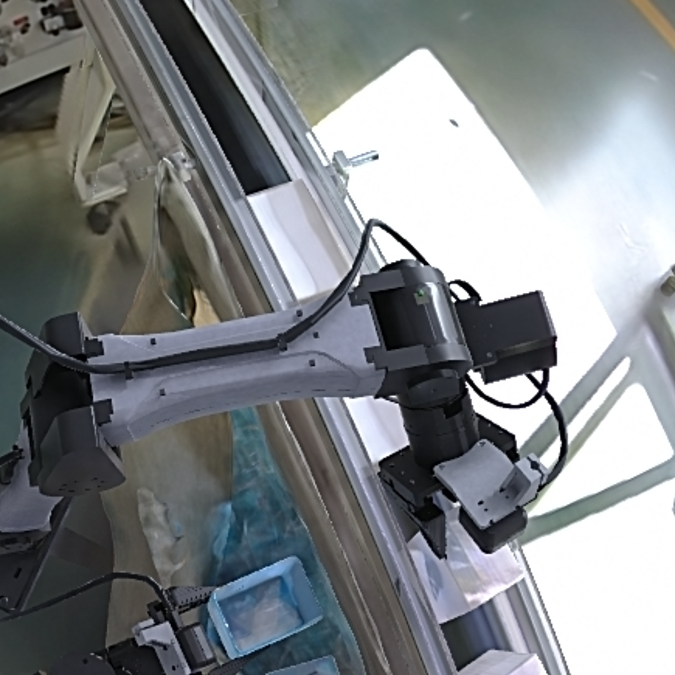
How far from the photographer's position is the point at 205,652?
59.4 cm

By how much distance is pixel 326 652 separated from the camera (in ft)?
2.987

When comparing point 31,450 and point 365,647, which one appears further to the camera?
point 365,647

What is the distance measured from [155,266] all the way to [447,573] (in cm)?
44.7

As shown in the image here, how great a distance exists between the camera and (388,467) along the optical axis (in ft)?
1.950

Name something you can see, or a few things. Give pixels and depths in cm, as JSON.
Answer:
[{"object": "blue tissue packet", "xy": [245, 623], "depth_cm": 73.1}]

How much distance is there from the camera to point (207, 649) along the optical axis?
596mm

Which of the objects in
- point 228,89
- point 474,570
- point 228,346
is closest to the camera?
point 228,346

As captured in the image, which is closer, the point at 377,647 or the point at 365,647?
the point at 377,647

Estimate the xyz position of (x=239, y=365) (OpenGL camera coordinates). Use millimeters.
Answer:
(-59, -17, -442)

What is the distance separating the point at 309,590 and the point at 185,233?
16.43 inches

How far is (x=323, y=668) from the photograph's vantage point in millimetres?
849

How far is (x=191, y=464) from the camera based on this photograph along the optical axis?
0.815 m

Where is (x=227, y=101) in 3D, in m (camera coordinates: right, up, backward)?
(-0.139, 0.326, -0.971)

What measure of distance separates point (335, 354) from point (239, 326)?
0.062 meters

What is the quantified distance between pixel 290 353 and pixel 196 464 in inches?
16.14

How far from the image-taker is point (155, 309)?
0.806 m

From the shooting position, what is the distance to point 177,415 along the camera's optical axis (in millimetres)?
450
